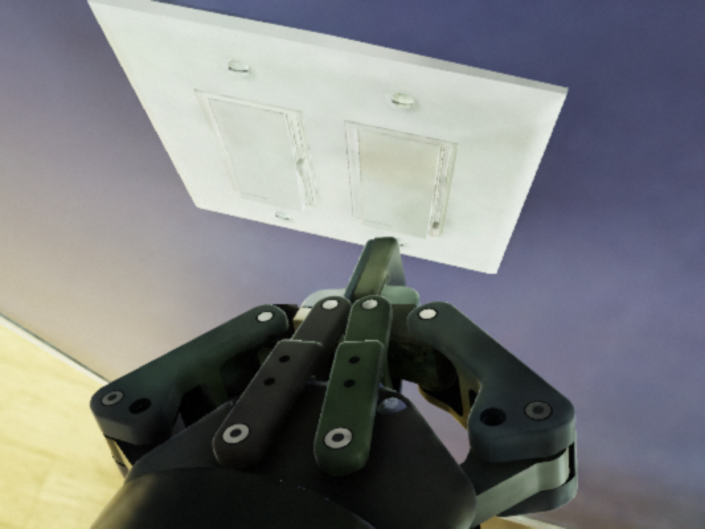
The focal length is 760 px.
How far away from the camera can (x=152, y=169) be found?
31.6 cm

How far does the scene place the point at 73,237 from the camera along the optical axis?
1.485 ft

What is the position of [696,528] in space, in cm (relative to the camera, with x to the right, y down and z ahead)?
(37.1, 28.5, 82.3)

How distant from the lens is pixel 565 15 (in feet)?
0.538

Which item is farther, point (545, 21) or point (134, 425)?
point (134, 425)

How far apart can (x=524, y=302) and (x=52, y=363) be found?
1335 millimetres

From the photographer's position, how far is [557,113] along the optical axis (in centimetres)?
19.4

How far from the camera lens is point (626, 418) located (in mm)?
469

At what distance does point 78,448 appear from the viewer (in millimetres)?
1422

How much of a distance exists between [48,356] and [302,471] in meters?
1.445

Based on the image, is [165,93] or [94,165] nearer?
[165,93]

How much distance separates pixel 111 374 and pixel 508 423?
0.994 metres

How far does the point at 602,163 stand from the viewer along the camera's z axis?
0.700 ft

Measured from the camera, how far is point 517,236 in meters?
0.273

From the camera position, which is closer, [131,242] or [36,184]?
[36,184]

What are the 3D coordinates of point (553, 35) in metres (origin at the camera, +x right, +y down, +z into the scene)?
(0.045, -0.051, 0.171)

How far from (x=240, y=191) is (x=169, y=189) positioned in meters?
0.065
